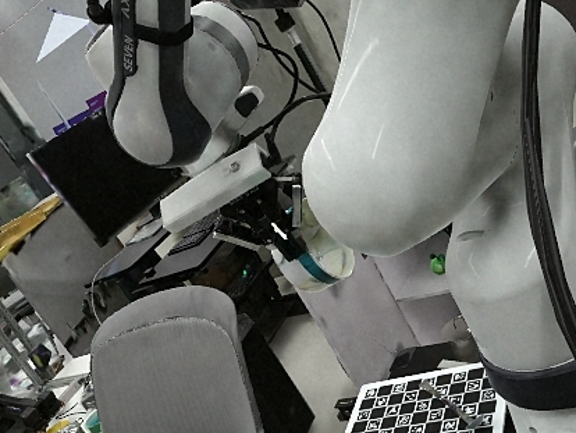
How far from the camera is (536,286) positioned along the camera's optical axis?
486 millimetres

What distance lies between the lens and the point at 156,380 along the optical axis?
1.186 m

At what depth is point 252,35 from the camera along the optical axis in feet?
2.250

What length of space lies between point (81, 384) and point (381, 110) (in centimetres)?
181.4

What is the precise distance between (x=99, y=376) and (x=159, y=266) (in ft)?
4.362

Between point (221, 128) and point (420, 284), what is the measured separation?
2.937 feet

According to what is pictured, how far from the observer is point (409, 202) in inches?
16.35

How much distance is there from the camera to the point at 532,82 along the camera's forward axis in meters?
0.359

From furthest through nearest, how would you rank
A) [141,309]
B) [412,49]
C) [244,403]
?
[141,309] → [244,403] → [412,49]

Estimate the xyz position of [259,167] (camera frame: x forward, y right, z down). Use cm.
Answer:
(69.7, -2.9, -4.9)

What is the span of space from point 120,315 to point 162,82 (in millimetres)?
747

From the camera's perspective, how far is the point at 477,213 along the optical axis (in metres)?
0.538

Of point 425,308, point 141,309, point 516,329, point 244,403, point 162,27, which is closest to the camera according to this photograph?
point 516,329

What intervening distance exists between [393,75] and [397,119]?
0.083 feet

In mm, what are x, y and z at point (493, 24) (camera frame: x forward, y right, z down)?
(399, 117, -109)

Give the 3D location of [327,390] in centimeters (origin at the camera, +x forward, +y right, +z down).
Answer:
(253.8, 15.0, 65.7)

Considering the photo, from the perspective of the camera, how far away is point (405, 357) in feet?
3.290

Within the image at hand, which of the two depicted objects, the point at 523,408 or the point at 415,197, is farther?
the point at 523,408

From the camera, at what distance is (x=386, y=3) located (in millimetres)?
404

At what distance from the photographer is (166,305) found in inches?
45.70

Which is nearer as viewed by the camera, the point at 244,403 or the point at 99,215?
the point at 244,403

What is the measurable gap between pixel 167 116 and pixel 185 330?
59.8 centimetres

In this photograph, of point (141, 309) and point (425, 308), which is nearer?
point (141, 309)
